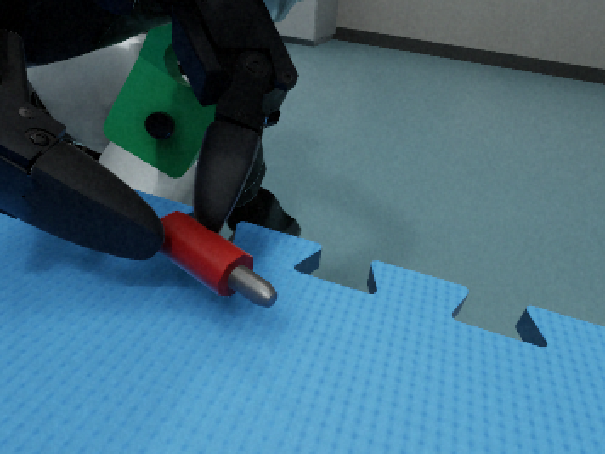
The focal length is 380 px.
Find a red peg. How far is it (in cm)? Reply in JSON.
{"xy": [201, 244], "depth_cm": 10.1}
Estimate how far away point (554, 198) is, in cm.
102.0
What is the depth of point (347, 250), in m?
0.742
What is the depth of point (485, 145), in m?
1.289
